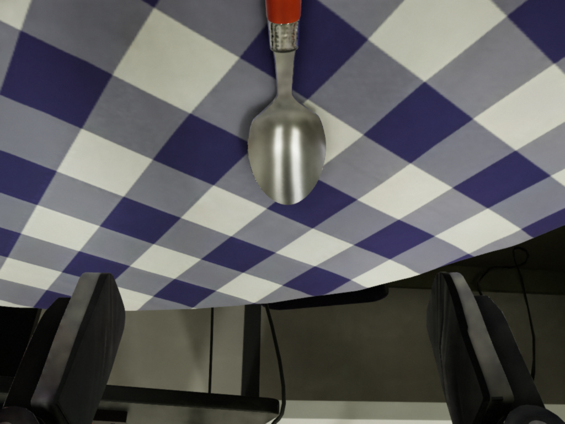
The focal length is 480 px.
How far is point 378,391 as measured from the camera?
1629 mm

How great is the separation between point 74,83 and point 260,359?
5.015ft

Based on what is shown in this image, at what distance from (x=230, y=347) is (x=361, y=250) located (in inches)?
54.63

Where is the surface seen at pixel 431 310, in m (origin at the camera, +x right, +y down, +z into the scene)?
(0.040, 0.027, 0.130)

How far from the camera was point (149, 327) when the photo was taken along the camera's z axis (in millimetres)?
1669

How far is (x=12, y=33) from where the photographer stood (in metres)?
0.206

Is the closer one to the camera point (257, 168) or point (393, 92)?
point (393, 92)

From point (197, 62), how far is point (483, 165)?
0.176m

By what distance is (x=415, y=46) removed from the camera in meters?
0.214

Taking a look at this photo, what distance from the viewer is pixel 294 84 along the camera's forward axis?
0.231m

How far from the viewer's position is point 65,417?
0.098 m

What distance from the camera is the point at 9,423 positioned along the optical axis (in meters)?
0.090

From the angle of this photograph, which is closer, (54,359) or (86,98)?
(54,359)

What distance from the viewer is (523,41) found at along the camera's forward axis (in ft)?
0.697

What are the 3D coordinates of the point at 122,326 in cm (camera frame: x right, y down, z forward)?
(-4.4, 3.2, 13.2)

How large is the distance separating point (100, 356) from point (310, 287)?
1.025ft
